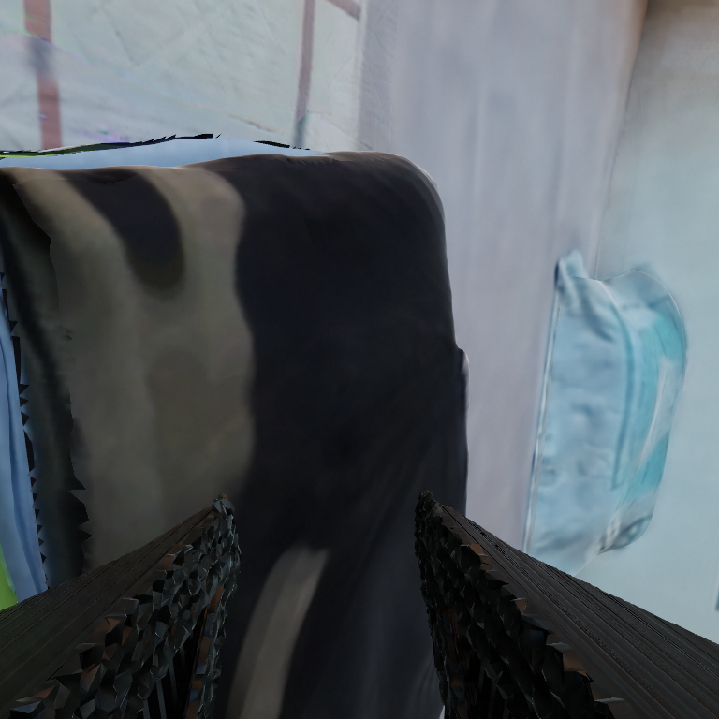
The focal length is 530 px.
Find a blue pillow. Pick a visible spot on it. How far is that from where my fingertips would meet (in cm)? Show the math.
Where the fingertips would meet: pixel (328, 525), depth ≈ 11.4 cm
Blue pillow: pixel (624, 320), depth ≈ 106.4 cm
Forward = object depth - fingertip depth = 106.4 - 11.4 = 95.0 cm
Right of the fingertips ≈ 59.2 cm
Down from the fingertips ≈ -11.5 cm
Straight-line distance = √(forward² + right² + down²) = √(95.0² + 59.2² + (-11.5)²) = 112.5 cm
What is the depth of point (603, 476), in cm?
109.2
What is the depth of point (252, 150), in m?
0.193
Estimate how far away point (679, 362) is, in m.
1.219
